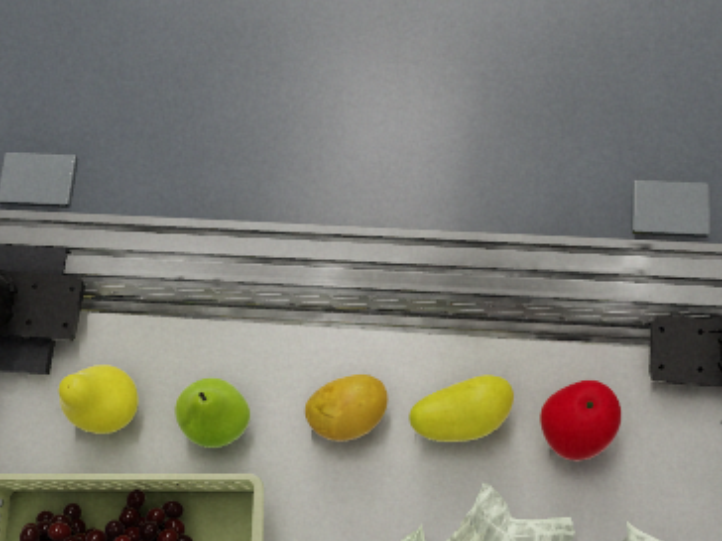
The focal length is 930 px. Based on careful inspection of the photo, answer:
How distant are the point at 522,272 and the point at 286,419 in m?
0.299

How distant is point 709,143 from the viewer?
3.453 ft

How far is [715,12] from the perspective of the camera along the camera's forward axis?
1103mm

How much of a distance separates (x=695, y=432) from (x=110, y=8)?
0.846 m

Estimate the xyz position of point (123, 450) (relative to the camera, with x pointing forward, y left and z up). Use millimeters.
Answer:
(984, 249, -191)

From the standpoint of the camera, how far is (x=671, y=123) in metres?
1.064

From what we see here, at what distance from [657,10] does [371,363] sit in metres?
0.545

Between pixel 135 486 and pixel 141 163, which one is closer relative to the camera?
pixel 135 486

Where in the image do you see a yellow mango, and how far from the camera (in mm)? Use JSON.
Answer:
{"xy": [477, 403], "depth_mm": 903}

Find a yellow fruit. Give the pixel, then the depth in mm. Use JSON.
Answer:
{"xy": [84, 405], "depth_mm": 929}

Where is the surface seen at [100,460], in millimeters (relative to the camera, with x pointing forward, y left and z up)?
(983, 274, -201)

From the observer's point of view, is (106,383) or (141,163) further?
(141,163)

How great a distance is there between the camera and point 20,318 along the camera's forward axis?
3.317ft

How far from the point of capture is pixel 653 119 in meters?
1.068

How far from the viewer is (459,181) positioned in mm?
1066

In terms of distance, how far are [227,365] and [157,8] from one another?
46.2 cm

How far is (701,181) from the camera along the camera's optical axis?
1039mm

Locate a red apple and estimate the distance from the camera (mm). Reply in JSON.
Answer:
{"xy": [586, 431], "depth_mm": 876}

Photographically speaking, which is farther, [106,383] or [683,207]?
[683,207]

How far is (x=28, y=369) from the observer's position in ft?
3.307
